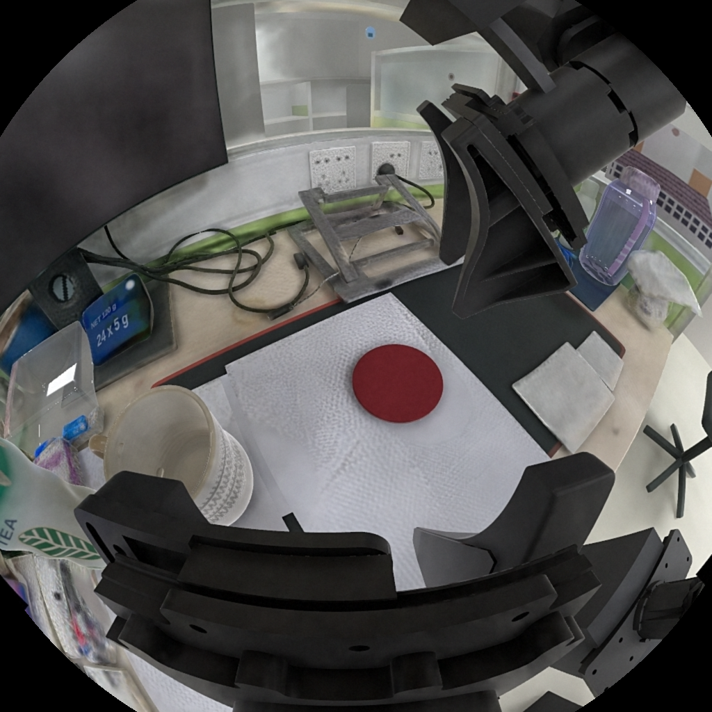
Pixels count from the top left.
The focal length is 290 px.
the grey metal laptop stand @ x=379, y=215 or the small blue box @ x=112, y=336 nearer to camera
small blue box
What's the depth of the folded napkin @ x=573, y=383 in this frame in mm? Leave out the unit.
263
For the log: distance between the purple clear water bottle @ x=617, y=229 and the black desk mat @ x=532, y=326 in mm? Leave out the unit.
285
